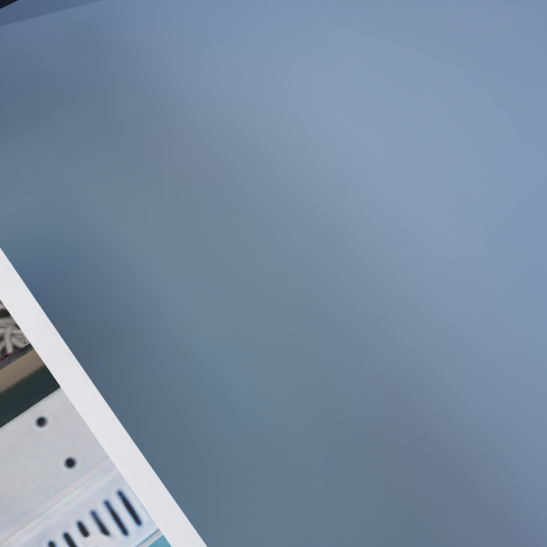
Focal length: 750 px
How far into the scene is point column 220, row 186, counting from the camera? ~192 millimeters.
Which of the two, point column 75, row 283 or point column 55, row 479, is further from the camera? Point column 55, row 479.
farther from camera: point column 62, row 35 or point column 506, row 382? Point column 62, row 35.
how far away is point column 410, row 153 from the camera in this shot ~202 millimeters.
